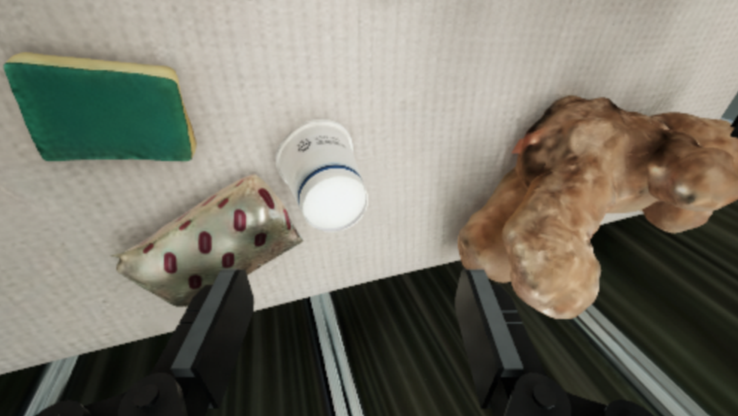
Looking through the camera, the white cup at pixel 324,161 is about 258mm away.
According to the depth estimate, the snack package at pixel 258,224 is 294mm from the camera.
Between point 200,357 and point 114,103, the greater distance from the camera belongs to point 114,103.
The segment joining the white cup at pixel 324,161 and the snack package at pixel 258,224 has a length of 89mm.
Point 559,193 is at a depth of 315mm.
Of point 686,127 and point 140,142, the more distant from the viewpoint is point 686,127.
